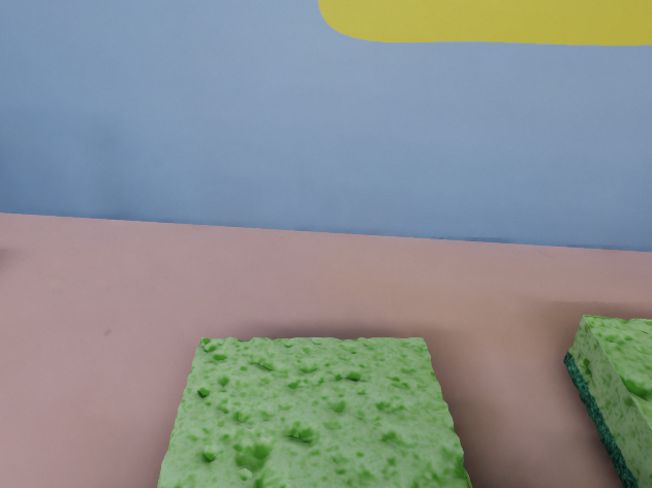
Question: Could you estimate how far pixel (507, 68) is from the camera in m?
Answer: Pixel (507, 68) sits about 0.287 m away.

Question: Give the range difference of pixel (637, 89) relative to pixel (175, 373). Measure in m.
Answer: Estimated 0.126 m.

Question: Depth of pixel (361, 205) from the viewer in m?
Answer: Estimated at 0.358 m.

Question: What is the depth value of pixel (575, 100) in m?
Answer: I'd estimate 0.286 m.

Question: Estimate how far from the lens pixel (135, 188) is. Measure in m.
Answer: That's 0.414 m.

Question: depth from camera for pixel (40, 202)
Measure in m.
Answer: Estimated at 0.462 m.

